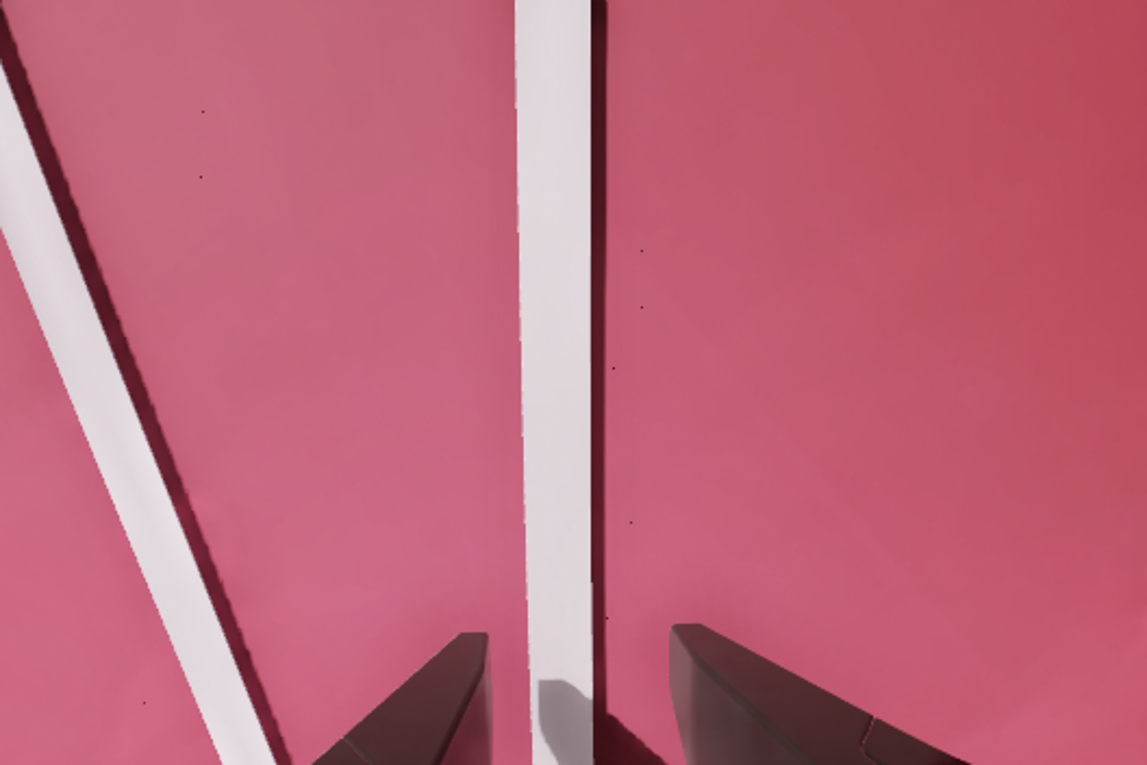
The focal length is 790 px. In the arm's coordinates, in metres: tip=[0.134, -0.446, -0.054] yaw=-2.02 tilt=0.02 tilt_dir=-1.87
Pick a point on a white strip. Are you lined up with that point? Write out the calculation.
White strip: pixel (544, 46)
Where the gripper would land: (572, 632)
Gap right in the image ≈ -0.002 m
Gap up in the image ≈ 0.081 m
Image right, in the arm's axes = (cos(yaw), sin(yaw)) = (cos(-2.02), sin(-2.02)) = (-0.434, -0.901)
Image up, in the arm's axes = (-sin(yaw), cos(yaw)) = (0.901, -0.434)
Move = gap right × image right + gap up × image up = -0.002 × (-0.434, -0.901) + 0.081 × (0.901, -0.434) = (0.074, -0.033) m
New position = tip + move = (0.134, -0.446) + (0.074, -0.033) = (0.208, -0.479) m
Length of the move = √(0.074² + (-0.033)²) = 0.081 m
Lined up (within 0.02 m)? 0.081 ≥ 0.02, so no
